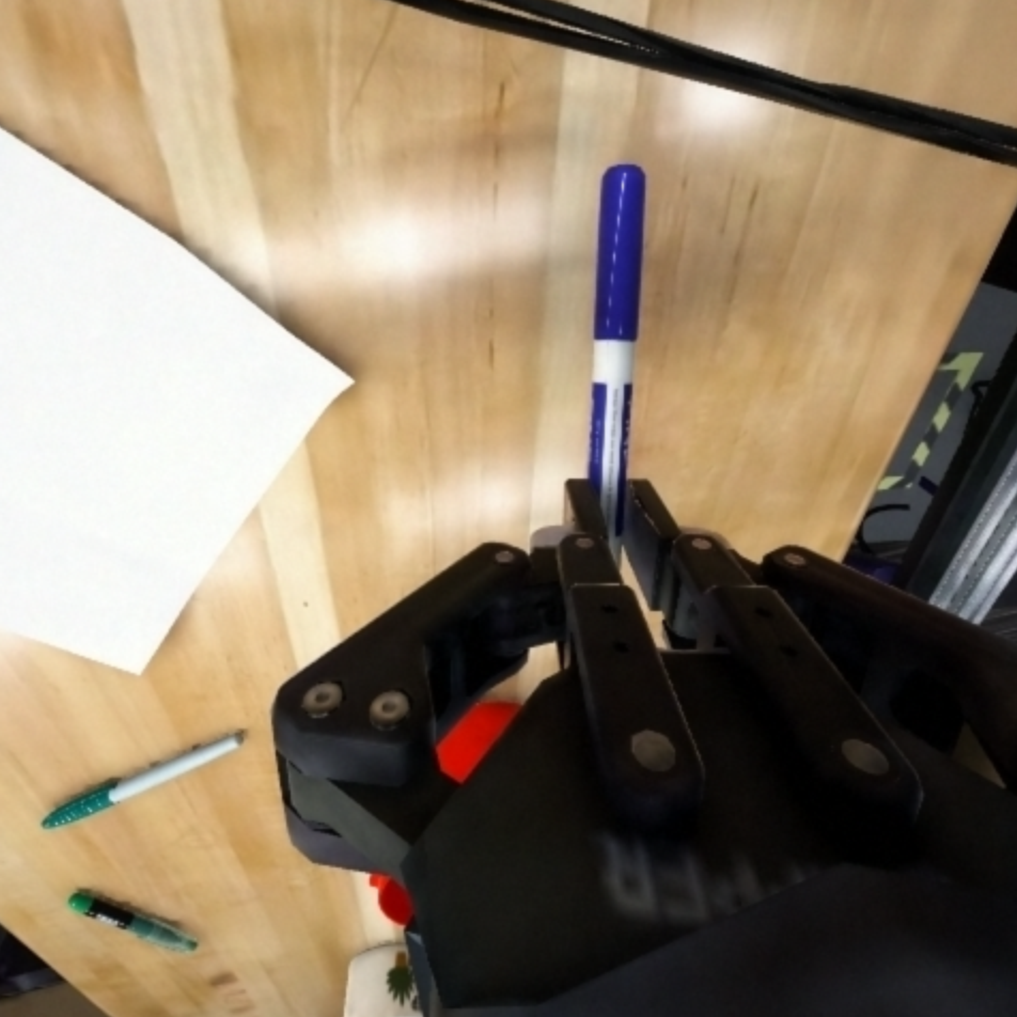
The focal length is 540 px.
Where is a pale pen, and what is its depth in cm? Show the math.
Location: (174, 768)
Opposite edges: (109, 796), (243, 736)
Size in pixels = √((243 − 109)² + (796 − 736)²) = 147 px
Real size ≈ 9.1 cm
Depth = focal length × real size ÷ size in pixels = 540 × 9.1 ÷ 147 = 33.4 cm
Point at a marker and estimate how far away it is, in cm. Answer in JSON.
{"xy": [607, 368], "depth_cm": 15.2}
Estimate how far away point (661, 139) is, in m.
0.195
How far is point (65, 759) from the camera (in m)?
0.321
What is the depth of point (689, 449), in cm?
27.1
